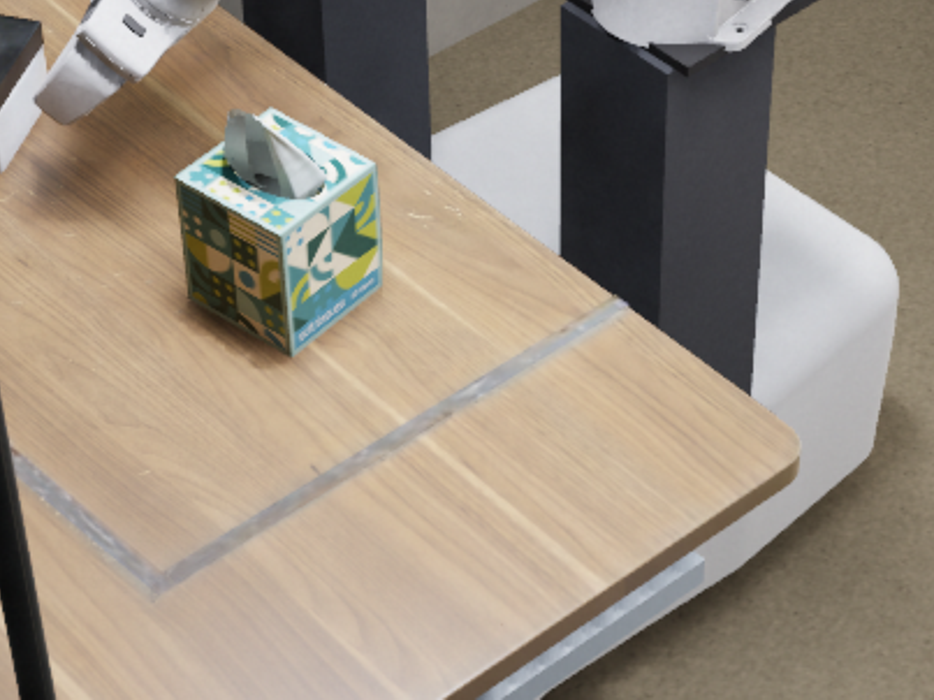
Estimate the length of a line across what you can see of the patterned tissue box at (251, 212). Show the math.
Physical size ≈ 19.2 cm
Opposite edges: (181, 172), (378, 287)
Apparent size = √((378 − 181)² + (287 − 172)²) = 228 px
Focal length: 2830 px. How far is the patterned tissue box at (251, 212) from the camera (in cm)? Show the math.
Depth = focal length × physical size / apparent size = 2830 × 19.2 / 228 = 238.3 cm
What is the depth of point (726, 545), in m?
3.108
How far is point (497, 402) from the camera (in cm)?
220.2
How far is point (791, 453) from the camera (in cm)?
216.4
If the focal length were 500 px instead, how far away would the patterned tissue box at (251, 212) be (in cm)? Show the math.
Depth = focal length × physical size / apparent size = 500 × 19.2 / 228 = 42.1 cm
